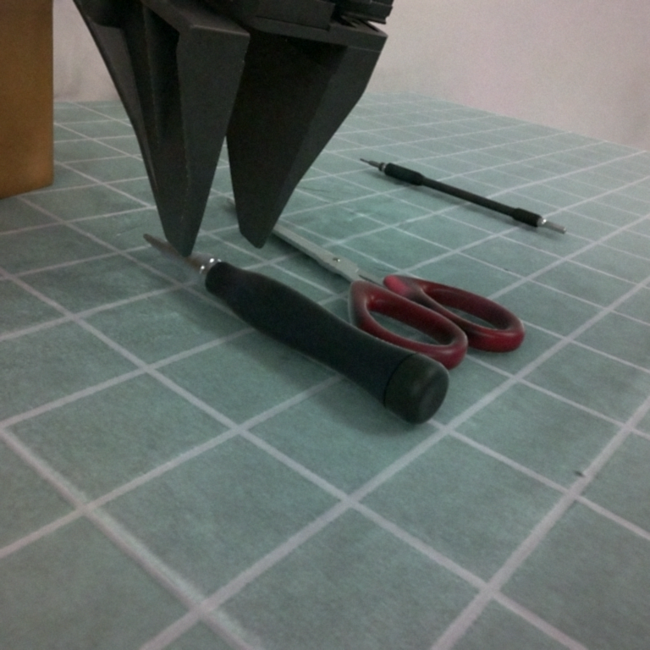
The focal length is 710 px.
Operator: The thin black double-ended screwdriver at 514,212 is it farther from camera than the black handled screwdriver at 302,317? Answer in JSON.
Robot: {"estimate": true}
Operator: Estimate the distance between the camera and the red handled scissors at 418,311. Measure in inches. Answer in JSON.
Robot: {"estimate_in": 10.1}
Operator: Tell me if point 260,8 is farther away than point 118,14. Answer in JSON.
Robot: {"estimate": false}
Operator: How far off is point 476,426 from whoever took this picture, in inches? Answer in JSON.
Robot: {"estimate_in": 8.3}
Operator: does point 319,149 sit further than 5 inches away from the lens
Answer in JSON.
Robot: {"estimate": true}
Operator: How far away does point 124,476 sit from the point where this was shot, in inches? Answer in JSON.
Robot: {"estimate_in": 6.7}
